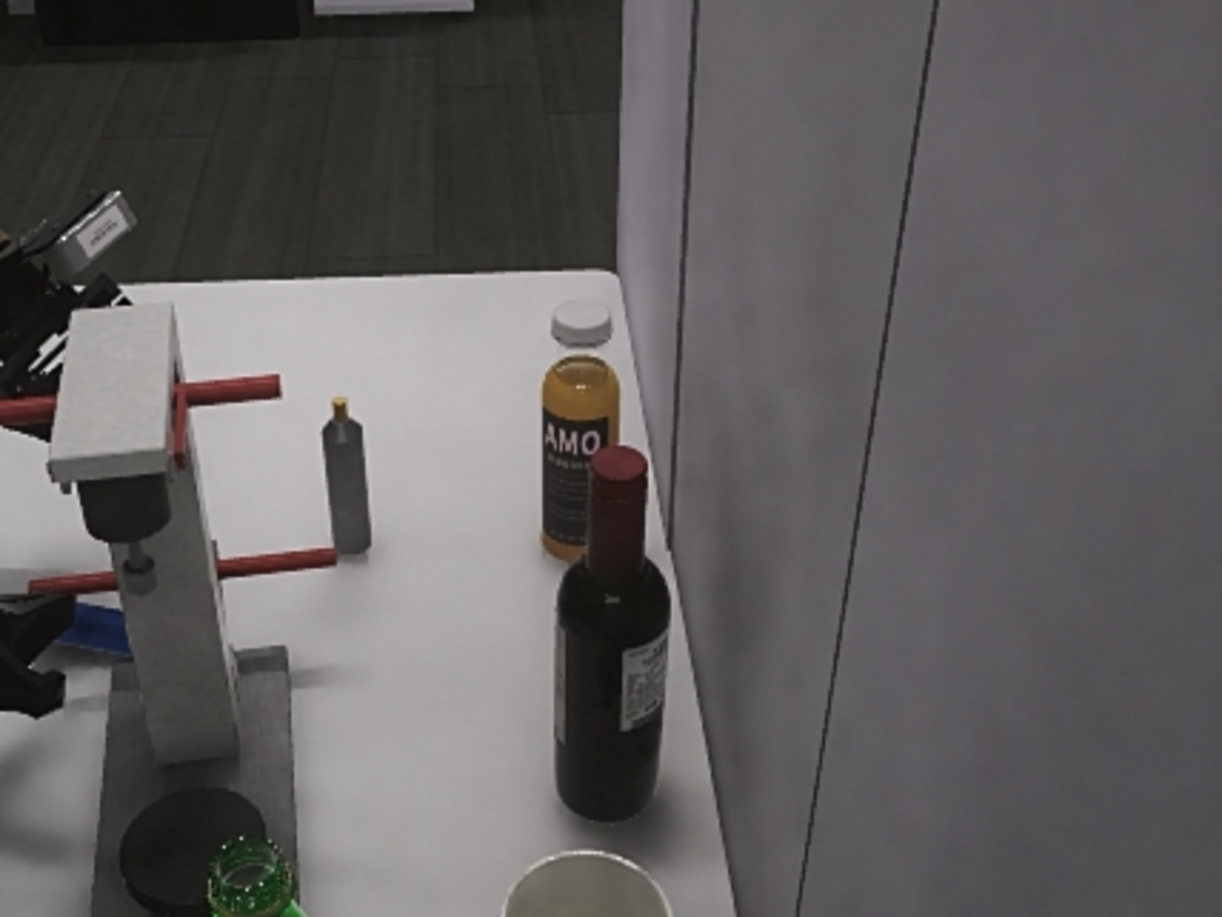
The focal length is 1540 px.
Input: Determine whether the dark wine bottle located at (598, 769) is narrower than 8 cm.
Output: yes
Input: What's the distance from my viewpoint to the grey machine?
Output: 68.0 cm
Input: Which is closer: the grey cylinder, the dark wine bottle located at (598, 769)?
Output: the dark wine bottle
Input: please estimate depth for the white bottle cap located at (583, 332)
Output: 96.4 cm
